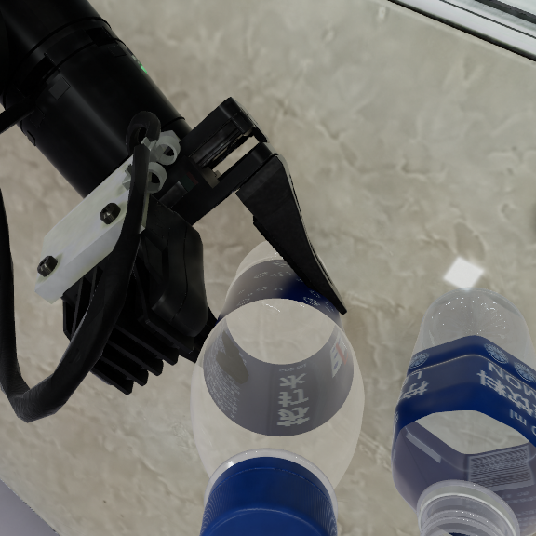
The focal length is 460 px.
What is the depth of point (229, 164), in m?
0.373
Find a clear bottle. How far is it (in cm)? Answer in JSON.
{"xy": [288, 414], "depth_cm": 12.0}
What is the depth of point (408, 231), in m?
0.325
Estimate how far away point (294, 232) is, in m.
0.182
